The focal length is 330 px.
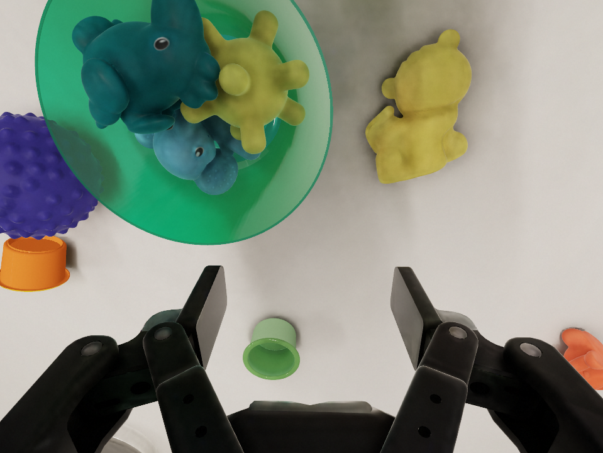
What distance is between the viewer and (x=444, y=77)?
201 mm

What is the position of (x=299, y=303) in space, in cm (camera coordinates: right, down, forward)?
(-0.2, 7.7, 32.8)

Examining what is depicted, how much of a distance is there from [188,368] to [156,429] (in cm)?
43.6

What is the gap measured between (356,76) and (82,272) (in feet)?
1.004

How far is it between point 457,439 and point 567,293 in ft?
0.785

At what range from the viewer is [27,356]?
371 mm

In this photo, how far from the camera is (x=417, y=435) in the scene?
0.066 m

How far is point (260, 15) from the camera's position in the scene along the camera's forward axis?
0.579 ft

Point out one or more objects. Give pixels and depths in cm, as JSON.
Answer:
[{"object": "small green container", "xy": [270, 348], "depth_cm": 34.8}, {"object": "yellow toy", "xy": [420, 97], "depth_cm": 20.9}, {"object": "teal toy", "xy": [143, 77], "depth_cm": 15.5}, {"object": "orange small stacking cup", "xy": [31, 262], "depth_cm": 26.6}]

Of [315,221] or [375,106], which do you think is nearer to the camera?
[375,106]

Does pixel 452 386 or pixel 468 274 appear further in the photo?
pixel 468 274

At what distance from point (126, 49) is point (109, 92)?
0.021 m

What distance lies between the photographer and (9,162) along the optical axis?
193 millimetres

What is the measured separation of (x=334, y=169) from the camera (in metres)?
0.267

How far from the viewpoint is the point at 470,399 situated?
98 mm

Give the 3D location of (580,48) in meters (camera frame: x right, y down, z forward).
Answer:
(0.192, -0.123, 0.225)

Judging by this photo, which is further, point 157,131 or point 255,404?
point 157,131

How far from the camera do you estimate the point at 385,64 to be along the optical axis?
232mm
